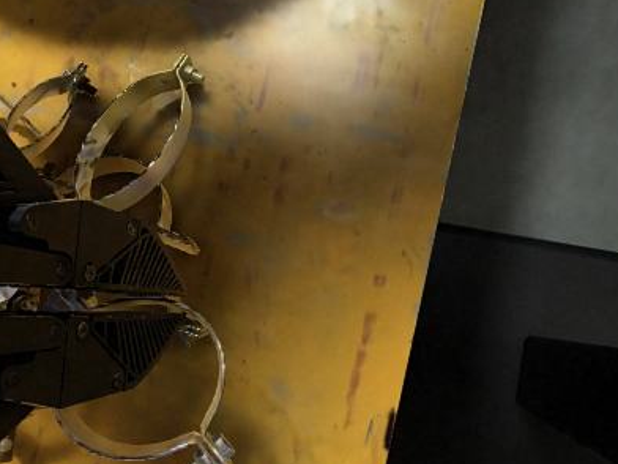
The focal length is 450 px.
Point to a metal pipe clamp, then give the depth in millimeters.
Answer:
[62, 300], 179 millimeters

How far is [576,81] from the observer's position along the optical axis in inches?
46.89

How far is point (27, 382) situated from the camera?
108mm

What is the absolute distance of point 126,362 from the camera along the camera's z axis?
0.490 feet

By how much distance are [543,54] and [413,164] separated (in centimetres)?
119.0

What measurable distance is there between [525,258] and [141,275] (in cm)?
93.6

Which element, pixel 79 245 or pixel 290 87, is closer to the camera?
pixel 79 245

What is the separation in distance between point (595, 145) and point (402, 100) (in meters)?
1.124

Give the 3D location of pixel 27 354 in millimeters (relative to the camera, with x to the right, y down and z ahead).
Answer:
(-67, 30, 111)

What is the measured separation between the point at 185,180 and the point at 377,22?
0.537 feet

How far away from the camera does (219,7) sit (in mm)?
320

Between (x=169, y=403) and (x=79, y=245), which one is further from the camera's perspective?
(x=169, y=403)

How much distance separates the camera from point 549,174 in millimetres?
1157

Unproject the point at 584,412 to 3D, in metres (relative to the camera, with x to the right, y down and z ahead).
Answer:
(0.396, 0.259, 0.597)

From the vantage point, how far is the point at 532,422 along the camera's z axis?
0.867 metres

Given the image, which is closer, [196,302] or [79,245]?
[79,245]

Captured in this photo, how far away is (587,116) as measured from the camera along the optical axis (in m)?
1.170

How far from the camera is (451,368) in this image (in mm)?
911
